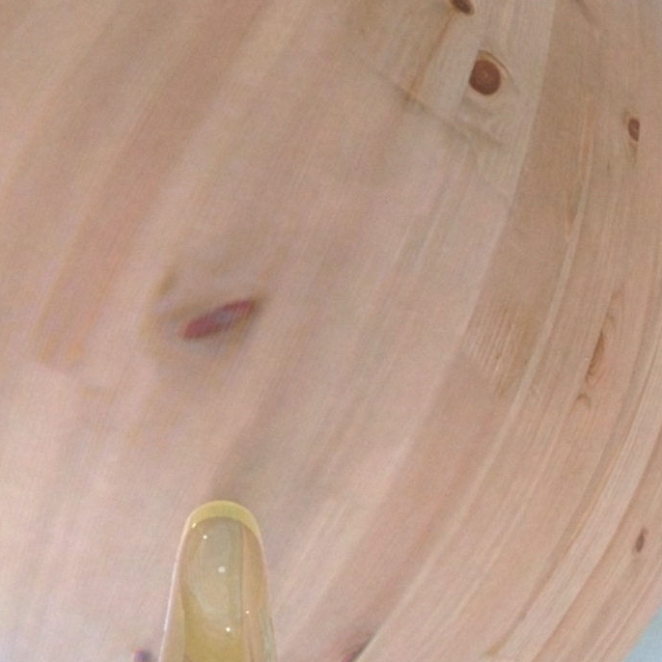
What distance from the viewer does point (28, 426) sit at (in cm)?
16.8

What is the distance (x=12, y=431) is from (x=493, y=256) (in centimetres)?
26.3

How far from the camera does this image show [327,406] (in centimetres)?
20.3

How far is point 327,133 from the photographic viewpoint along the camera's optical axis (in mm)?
204

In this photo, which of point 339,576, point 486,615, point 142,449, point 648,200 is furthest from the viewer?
point 648,200

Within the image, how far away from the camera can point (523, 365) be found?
0.753 ft

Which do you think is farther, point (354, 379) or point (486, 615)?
point (486, 615)

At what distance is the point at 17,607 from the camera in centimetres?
16.1

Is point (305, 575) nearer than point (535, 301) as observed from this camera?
Yes

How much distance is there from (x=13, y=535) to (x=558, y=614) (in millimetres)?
370

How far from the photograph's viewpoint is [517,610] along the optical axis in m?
0.238

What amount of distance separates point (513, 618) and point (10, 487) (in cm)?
32.6

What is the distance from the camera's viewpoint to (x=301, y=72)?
20.1cm

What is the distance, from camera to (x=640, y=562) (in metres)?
0.271

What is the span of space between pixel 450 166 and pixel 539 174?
0.064m

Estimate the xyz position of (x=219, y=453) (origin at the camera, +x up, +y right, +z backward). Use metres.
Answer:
(-0.056, -0.051, -0.190)

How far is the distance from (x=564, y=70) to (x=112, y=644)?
1.533 feet

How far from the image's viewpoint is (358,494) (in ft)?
0.679

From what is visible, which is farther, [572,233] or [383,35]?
[572,233]

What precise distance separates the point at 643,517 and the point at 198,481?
0.335 meters

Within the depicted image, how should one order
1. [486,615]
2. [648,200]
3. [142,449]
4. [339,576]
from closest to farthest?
[142,449]
[339,576]
[486,615]
[648,200]

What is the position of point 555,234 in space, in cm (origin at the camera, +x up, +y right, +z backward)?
(6.2, 13.5, -23.6)

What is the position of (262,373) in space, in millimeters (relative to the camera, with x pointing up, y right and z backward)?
(-19, -31, -195)
